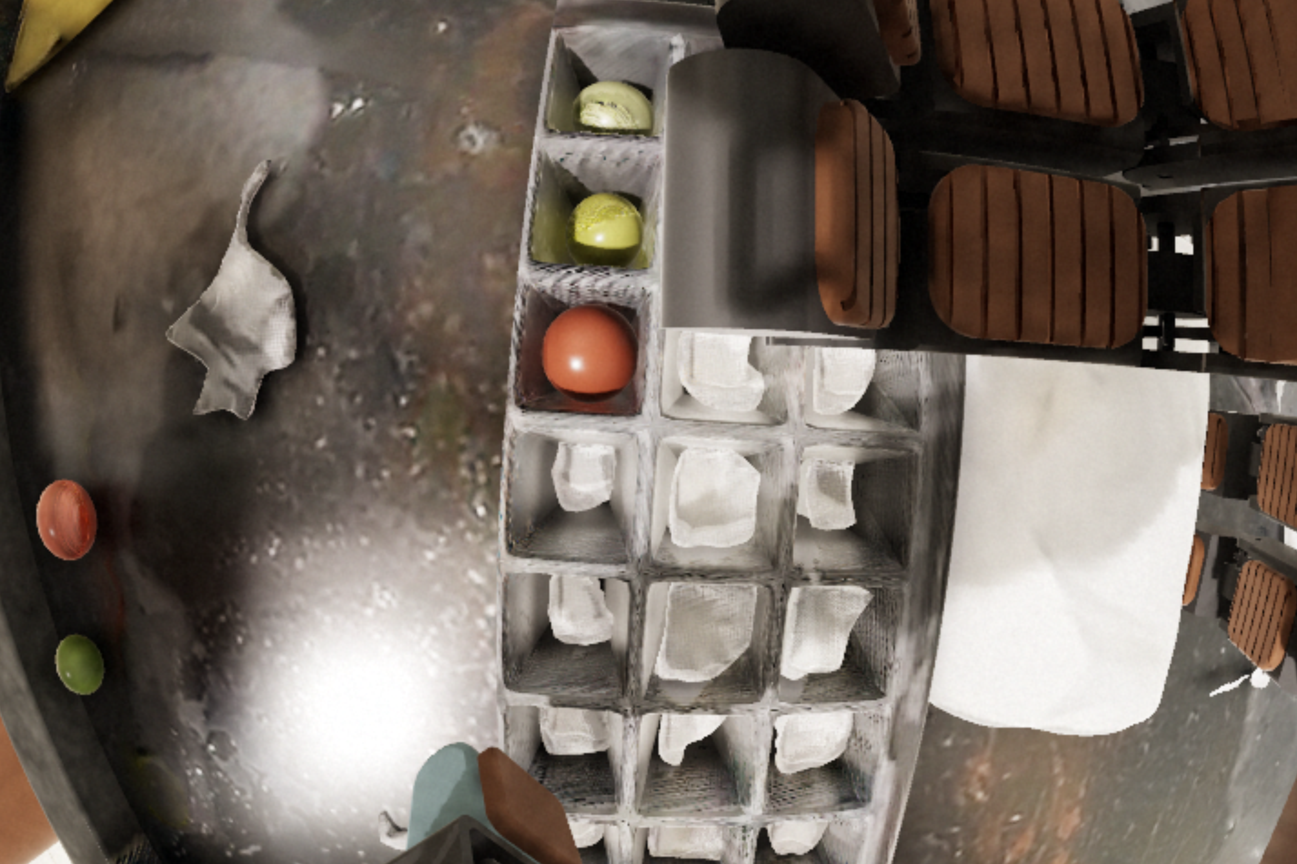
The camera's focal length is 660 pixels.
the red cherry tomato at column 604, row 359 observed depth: 0.123 m
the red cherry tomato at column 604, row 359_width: 0.019 m
